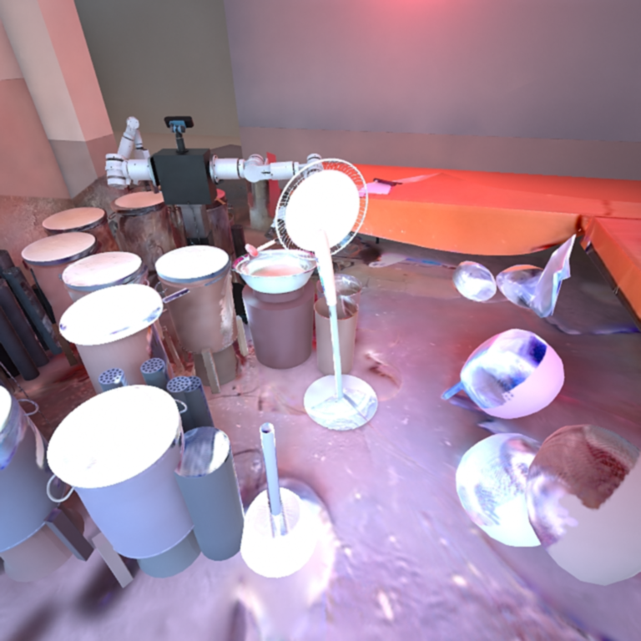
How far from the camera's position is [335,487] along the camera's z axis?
189.8 centimetres

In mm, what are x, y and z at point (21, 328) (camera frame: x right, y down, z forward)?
(-1902, 50, 2442)

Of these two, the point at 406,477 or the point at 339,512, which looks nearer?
the point at 339,512

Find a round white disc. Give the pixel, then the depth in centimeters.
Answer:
[93,275], 198.9 centimeters

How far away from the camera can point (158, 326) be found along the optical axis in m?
2.351

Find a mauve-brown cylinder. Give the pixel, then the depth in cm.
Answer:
(275, 338), 240.7 cm

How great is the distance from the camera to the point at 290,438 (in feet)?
7.005

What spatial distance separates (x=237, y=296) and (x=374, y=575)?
6.435ft

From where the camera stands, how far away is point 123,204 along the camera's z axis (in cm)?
285.5

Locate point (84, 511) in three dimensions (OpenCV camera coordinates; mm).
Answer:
(-1112, 900, 1812)

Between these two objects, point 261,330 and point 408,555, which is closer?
point 408,555

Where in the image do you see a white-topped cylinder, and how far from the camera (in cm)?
(211, 341), 225.0 cm

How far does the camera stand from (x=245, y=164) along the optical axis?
223.1 cm

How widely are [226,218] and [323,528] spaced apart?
2372mm

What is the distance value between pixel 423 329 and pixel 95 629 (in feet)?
8.039

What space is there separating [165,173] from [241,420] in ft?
4.894

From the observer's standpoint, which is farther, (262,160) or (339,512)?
(262,160)

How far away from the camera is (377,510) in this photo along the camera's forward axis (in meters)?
1.804

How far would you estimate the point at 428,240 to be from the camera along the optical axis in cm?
303.0

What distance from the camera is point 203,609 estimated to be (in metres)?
1.496
